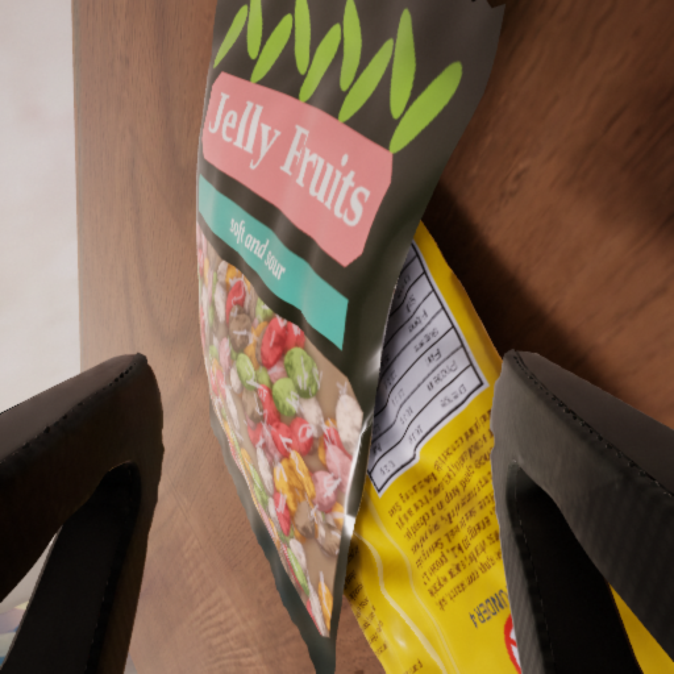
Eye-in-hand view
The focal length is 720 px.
| sensor-to-spot at pixel (300,46) distance (centimeters) | 15.3 |
| sensor-to-spot at pixel (435,166) distance (centimeters) | 11.0 |
| sensor-to-spot at pixel (277,177) distance (centimeters) | 15.7 |
| sensor-to-spot at pixel (294,152) distance (centimeters) | 15.3 |
| sensor-to-spot at pixel (315,603) distance (centimeters) | 17.1 |
